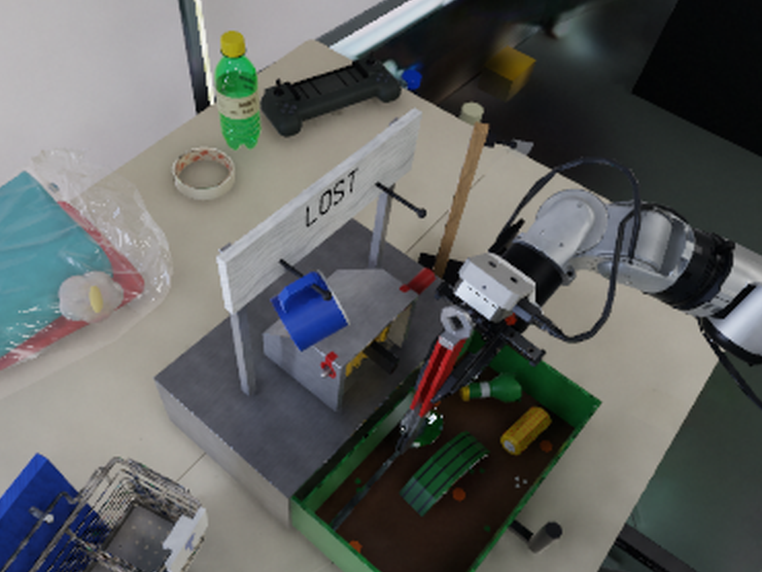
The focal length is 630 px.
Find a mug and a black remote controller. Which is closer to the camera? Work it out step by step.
Mug: pixel (301, 303), depth ≈ 49.1 cm
Black remote controller: pixel (289, 114), depth ≈ 93.0 cm
Depths: 49.1 < 93.0
Closer to the camera: mug
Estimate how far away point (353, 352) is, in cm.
55.3
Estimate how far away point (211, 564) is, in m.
0.634
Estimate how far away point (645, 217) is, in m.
0.486
